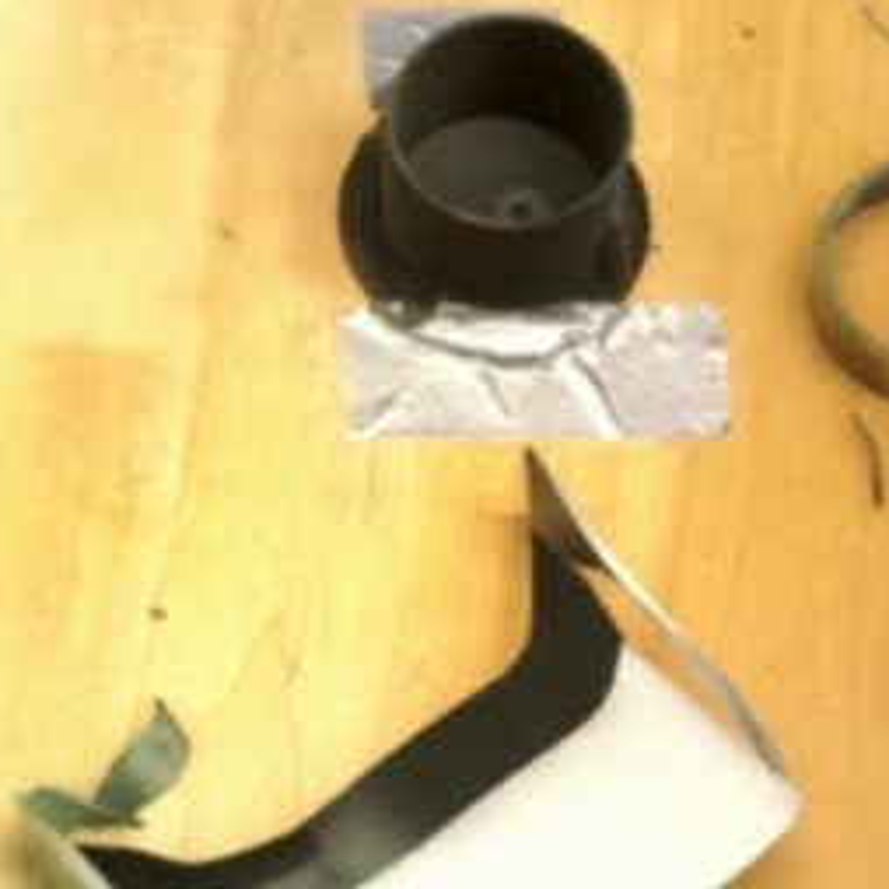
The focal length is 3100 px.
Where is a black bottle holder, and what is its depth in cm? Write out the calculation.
Position in the image: (533, 82)
Edges: (473, 17), (508, 314)
Apparent span = √((508 − 473)² + (314 − 17)²) = 299 px
True span ≈ 9.9 cm
Depth = focal length × true span / apparent span = 3100 × 9.9 / 299 = 102.6 cm
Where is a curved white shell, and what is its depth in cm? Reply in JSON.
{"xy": [568, 852], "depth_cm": 87.2}
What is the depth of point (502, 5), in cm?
109.0
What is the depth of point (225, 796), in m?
0.968
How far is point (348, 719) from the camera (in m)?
0.977
